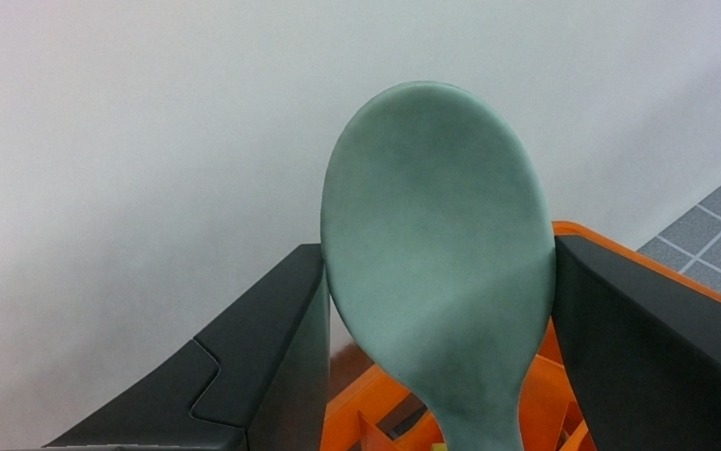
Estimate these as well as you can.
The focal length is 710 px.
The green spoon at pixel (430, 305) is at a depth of 4.3 inches.
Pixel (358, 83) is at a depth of 9.4 inches.
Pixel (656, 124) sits 15.8 inches from the camera.
